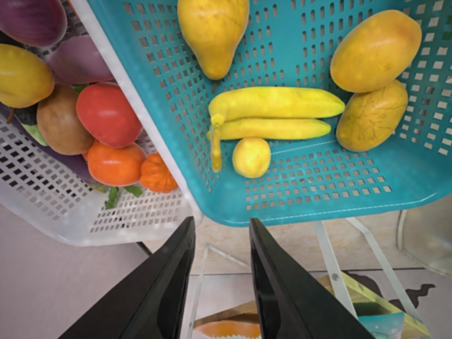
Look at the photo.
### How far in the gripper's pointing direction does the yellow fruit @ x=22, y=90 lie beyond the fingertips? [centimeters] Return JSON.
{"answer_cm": 11}

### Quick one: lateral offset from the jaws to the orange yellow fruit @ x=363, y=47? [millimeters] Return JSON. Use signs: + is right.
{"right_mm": 118}

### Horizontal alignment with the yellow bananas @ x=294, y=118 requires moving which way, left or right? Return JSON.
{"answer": "right"}

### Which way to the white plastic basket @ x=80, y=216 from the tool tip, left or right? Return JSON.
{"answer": "left"}

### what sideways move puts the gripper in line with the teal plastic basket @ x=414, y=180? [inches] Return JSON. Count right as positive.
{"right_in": 8}

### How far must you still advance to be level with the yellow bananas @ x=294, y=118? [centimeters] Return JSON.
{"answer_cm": 15}

